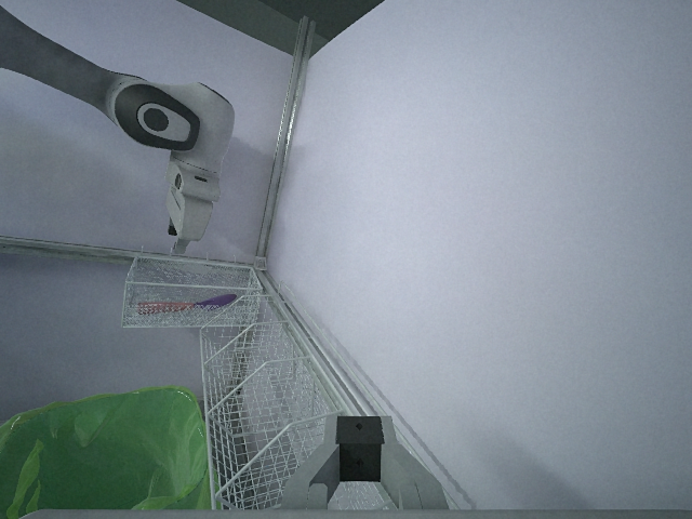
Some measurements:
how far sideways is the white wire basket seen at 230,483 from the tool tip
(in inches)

4.9 inches to the left or so.

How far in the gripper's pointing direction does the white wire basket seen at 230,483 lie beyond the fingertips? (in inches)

It's 5.2 inches.

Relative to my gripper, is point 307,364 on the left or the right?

Hmm, left.

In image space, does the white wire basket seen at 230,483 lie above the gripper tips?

No.

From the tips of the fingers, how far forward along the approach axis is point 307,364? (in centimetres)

Around 28.8 centimetres to go.

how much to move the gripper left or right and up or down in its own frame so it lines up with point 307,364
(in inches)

You'd move 2.5 inches to the left and 5.7 inches down.

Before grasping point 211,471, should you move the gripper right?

no

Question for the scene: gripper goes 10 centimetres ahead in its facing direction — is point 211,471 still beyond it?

yes

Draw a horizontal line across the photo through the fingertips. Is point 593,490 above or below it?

Point 593,490 appears below the fingertips in the photo.

